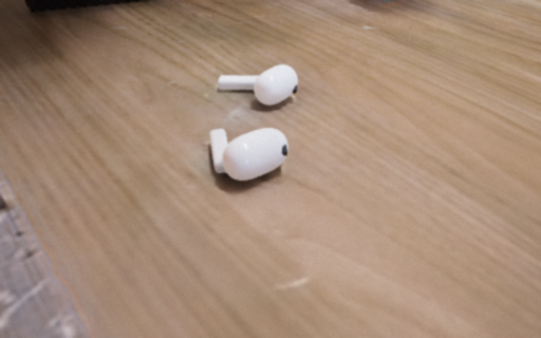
Between pixel <87, 312> and the white earbud at <267, 154>, the one that lies farther from the camera is the white earbud at <267, 154>.
The segment joining pixel <200, 214> and the white earbud at <267, 154> has a length of 3 cm.
The segment joining pixel <111, 104> and pixel <376, 125> has a length of 12 cm.
The nearer to the camera, of pixel <47, 56> and pixel <200, 214>, is pixel <200, 214>.
